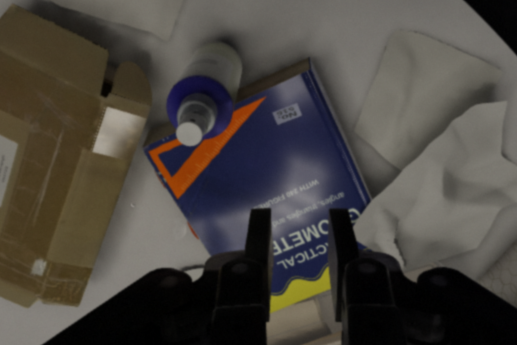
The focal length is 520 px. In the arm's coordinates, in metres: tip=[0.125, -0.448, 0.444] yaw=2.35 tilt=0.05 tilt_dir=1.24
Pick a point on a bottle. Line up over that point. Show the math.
Bottle: pixel (205, 106)
Where the gripper would land: (282, 40)
Error right in the image ≈ -0.058 m
Error up in the image ≈ -0.017 m
Image right, in the arm's axes = (cos(yaw), sin(yaw)) = (cos(2.35), sin(2.35)) = (-0.703, 0.711)
Image up, in the arm's axes = (-sin(yaw), cos(yaw)) = (-0.711, -0.703)
Move = error right · image right + error up · image up = -0.058 · (-0.703, 0.711) + (-0.017) · (-0.711, -0.703) = (0.053, -0.029) m
New position = tip + move = (0.125, -0.448) + (0.053, -0.029) = (0.178, -0.477) m
Distance to move = √(0.053² + (-0.029)²) = 0.060 m
Lined up before the move (within 0.02 m)? 0.060 ≥ 0.02, so no
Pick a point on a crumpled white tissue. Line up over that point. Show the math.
Crumpled white tissue: pixel (439, 213)
Where the gripper would land: (282, 40)
Error right in the image ≈ 0.173 m
Error up in the image ≈ -0.183 m
Image right, in the arm's axes = (cos(yaw), sin(yaw)) = (cos(2.35), sin(2.35)) = (-0.703, 0.711)
Image up, in the arm's axes = (-sin(yaw), cos(yaw)) = (-0.711, -0.703)
Move = error right · image right + error up · image up = 0.173 · (-0.703, 0.711) + (-0.183) · (-0.711, -0.703) = (0.008, 0.252) m
New position = tip + move = (0.125, -0.448) + (0.008, 0.252) = (0.133, -0.196) m
Distance to move = √(0.008² + 0.252²) = 0.252 m
Lined up before the move (within 0.02 m)? 0.252 ≥ 0.02, so no
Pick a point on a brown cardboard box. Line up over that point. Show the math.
Brown cardboard box: pixel (15, 179)
Where the gripper would land: (282, 40)
Error right in the image ≈ -0.260 m
Error up in the image ≈ -0.123 m
Image right, in the arm's axes = (cos(yaw), sin(yaw)) = (cos(2.35), sin(2.35)) = (-0.703, 0.711)
Image up, in the arm's axes = (-sin(yaw), cos(yaw)) = (-0.711, -0.703)
Move = error right · image right + error up · image up = -0.260 · (-0.703, 0.711) + (-0.123) · (-0.711, -0.703) = (0.270, -0.098) m
New position = tip + move = (0.125, -0.448) + (0.270, -0.098) = (0.395, -0.546) m
Distance to move = √(0.270² + (-0.098)²) = 0.287 m
Lined up before the move (within 0.02 m)? 0.287 ≥ 0.02, so no
